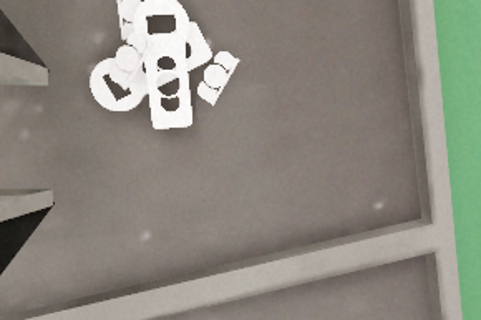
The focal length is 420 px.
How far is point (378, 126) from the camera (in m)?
0.22
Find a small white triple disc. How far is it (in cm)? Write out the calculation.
Pixel: (218, 72)
Edges: (202, 99), (228, 54)
Size in pixels = √((228 − 202)² + (99 − 54)²) = 52 px
Real size ≈ 2.5 cm
Distance from the camera = focal length × real size / size in pixels = 420 × 2.5 / 52 = 20.2 cm
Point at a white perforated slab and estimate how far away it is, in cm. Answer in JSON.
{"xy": [165, 45], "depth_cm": 18.9}
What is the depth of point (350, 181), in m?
0.23
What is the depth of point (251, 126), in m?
0.21
